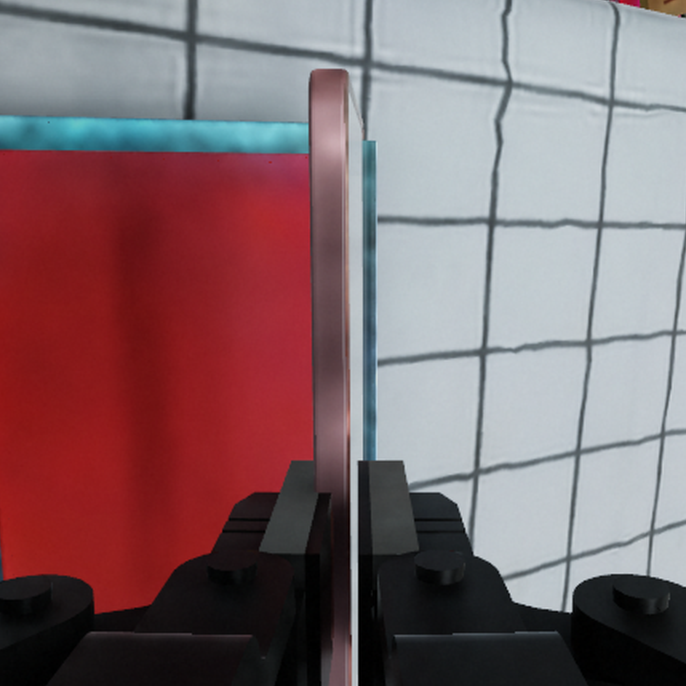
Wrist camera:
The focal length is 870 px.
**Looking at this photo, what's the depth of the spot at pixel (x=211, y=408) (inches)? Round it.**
The depth is 7 inches.

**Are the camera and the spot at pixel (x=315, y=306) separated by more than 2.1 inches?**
Yep

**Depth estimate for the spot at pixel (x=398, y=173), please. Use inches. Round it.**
Depth: 9 inches.

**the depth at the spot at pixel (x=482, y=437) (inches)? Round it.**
It's 10 inches away.

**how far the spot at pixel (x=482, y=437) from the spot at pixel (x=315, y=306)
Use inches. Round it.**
About 7 inches apart.

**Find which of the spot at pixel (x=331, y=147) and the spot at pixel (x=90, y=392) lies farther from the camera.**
That's the spot at pixel (x=90, y=392).

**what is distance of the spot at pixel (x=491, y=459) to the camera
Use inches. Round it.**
The depth is 11 inches.

